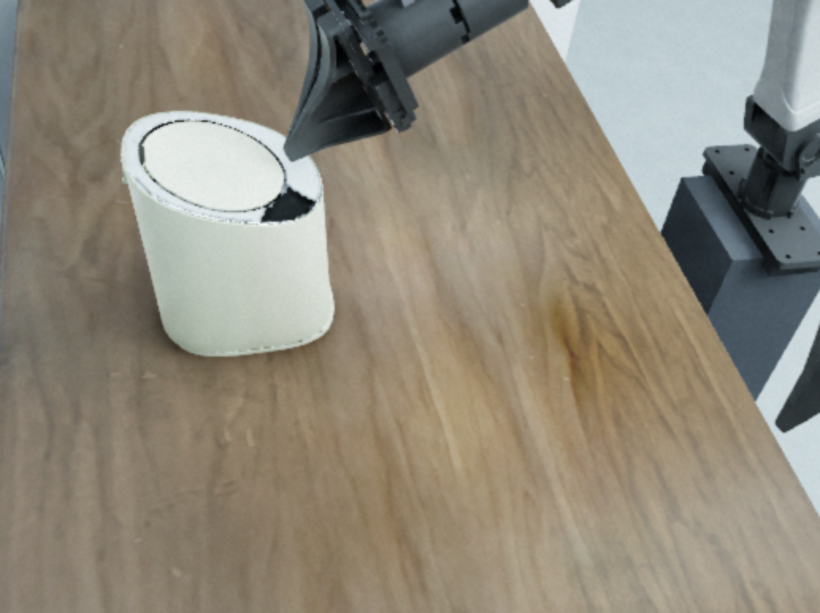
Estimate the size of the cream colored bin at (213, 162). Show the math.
Actual span ≈ 18.2 cm
Opposite edges: (217, 115), (235, 351)
Apparent span = sqrt((235 - 217)^2 + (351 - 115)^2) = 237 px
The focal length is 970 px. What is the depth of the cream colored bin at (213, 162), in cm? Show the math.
Depth = focal length * actual span / apparent span = 970 * 18.2 / 237 = 74.5 cm
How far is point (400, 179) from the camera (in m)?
0.94
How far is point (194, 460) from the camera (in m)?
0.70
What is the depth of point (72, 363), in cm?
73.8
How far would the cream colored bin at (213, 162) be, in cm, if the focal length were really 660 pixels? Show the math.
Depth = focal length * actual span / apparent span = 660 * 18.2 / 237 = 50.7 cm
